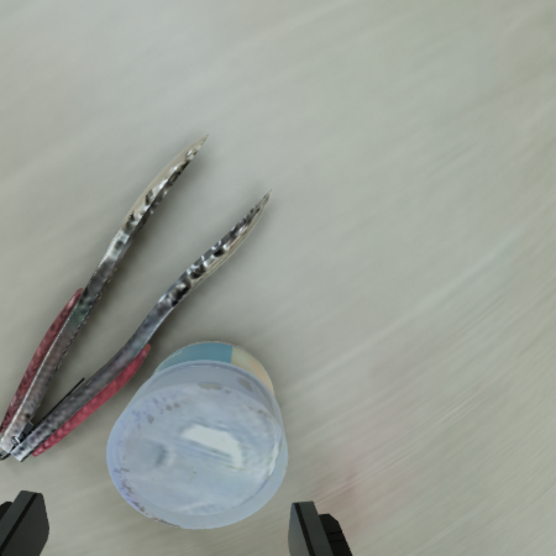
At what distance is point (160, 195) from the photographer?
0.22 metres

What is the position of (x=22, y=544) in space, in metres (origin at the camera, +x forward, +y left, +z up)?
(0.105, 0.073, -0.088)

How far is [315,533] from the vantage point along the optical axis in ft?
0.40

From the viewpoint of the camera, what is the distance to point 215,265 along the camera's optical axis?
0.20 metres

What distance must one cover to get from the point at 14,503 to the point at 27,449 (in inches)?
4.83

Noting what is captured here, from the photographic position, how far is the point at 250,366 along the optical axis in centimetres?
21.5

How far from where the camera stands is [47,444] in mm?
218

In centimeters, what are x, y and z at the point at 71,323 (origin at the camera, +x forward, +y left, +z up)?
(20.5, 10.3, -2.5)

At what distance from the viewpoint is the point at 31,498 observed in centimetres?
11.9

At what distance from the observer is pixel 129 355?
0.695 feet

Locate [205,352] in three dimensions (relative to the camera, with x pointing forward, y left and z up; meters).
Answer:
(0.212, 0.034, -0.037)

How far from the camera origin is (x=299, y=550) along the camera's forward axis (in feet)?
0.40

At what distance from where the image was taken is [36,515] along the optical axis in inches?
4.67
